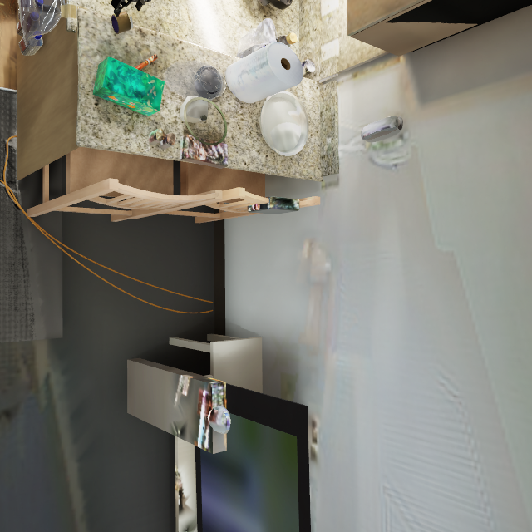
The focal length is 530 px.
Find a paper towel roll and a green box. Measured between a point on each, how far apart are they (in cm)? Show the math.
Paper towel roll: pixel (272, 75), depth ≈ 204.9 cm
Green box: pixel (120, 82), depth ≈ 185.3 cm
Gap in the image plane ≈ 54.0 cm
Depth gap = 204.9 − 185.3 = 19.6 cm
Straight-line distance = √(gap in the image plane² + depth gap²) = √(54.0² + 19.6²) = 57.4 cm
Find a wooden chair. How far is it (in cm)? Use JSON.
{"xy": [95, 176], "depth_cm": 220.6}
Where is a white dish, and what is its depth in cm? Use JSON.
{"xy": [283, 133], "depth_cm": 242.9}
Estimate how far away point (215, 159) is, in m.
2.140
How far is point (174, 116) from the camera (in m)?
2.088
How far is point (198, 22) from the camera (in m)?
2.299
